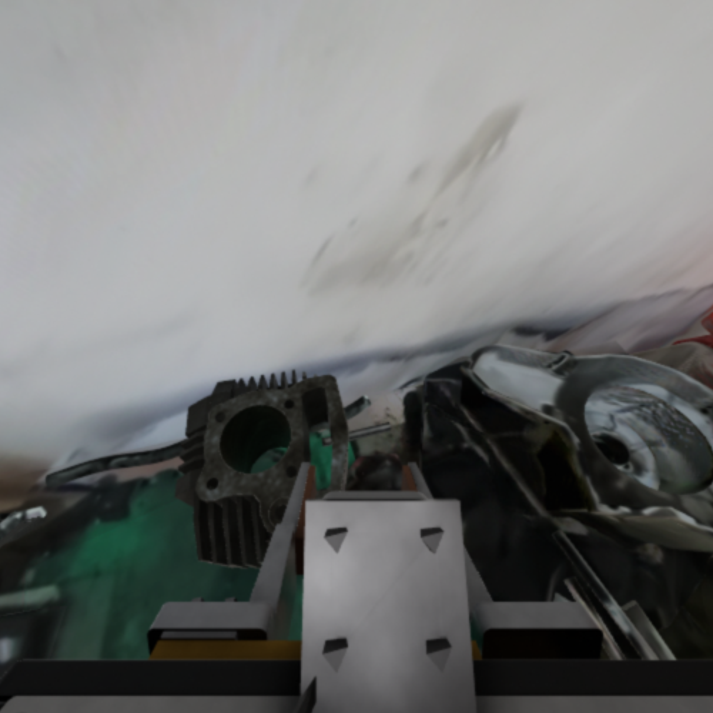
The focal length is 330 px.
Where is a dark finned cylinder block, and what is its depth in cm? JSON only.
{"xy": [223, 498], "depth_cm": 22.8}
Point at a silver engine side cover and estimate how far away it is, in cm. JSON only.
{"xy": [656, 442], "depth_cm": 27.9}
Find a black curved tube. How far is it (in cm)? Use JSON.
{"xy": [74, 472], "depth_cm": 32.1}
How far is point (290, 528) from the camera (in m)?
0.108
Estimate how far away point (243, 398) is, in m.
0.272
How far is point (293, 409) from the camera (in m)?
0.265
